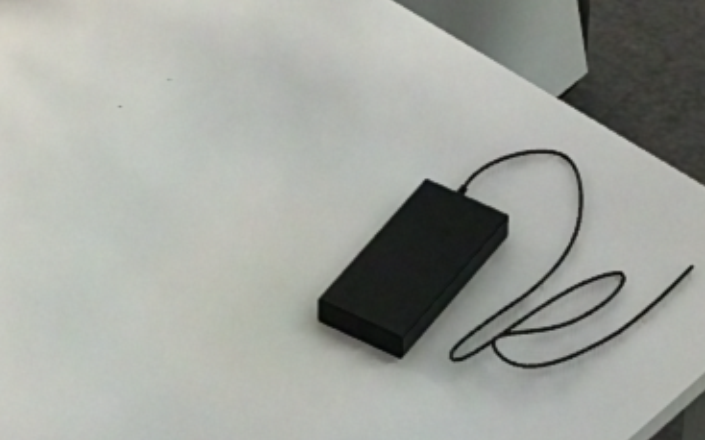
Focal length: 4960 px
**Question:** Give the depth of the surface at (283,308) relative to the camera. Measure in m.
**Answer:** 4.45m

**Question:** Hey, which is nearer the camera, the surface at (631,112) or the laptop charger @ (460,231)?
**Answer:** The laptop charger @ (460,231)

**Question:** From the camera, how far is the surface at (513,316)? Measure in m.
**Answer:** 4.45m

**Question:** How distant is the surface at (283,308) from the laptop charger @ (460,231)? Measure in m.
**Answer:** 0.18m

